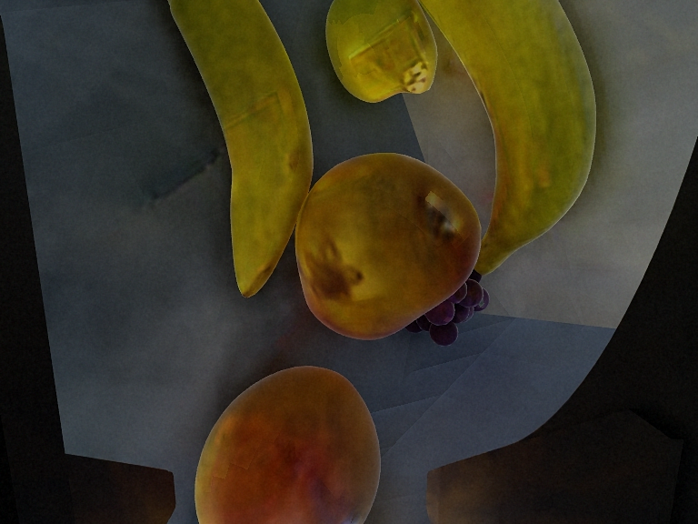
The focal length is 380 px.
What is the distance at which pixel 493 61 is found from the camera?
0.147m

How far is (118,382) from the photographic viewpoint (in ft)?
0.478

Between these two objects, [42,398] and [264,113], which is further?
[264,113]

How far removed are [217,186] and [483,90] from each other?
0.120 metres

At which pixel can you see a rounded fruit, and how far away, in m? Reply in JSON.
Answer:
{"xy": [383, 277], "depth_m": 0.130}

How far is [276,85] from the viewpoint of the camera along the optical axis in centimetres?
14.5

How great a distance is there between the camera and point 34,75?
0.132 m

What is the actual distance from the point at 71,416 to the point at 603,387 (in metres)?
0.165

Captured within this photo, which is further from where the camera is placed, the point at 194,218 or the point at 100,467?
the point at 194,218

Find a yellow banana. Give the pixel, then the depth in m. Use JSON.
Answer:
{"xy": [546, 53], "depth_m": 0.139}

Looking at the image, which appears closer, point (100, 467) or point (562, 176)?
point (100, 467)

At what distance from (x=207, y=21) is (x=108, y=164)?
0.064 meters

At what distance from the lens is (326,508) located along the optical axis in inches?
4.67

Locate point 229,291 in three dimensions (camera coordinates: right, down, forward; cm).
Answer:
(-5.3, 1.3, 17.0)

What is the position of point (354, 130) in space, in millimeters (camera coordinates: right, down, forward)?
(3, -72, 211)

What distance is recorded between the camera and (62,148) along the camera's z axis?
0.448 ft

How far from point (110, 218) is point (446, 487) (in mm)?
143

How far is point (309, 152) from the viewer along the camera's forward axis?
0.513 feet

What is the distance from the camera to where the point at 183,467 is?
6.23 inches

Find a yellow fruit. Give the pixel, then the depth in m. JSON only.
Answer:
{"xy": [250, 117], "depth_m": 0.144}
